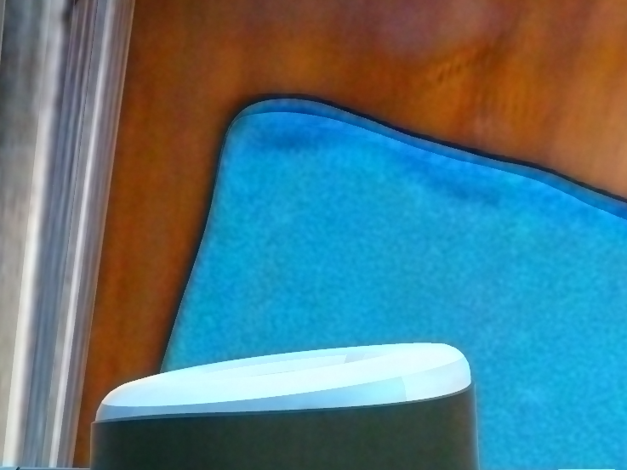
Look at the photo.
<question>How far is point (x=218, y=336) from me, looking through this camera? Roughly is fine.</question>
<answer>8 inches</answer>
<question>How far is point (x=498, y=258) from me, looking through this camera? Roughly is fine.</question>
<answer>8 inches</answer>
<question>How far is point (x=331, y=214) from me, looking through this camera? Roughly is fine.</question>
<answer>8 inches</answer>
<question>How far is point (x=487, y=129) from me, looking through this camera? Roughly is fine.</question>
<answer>8 inches</answer>
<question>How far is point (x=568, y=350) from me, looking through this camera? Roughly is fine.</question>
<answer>8 inches</answer>
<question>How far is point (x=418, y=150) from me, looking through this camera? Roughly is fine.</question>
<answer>8 inches</answer>
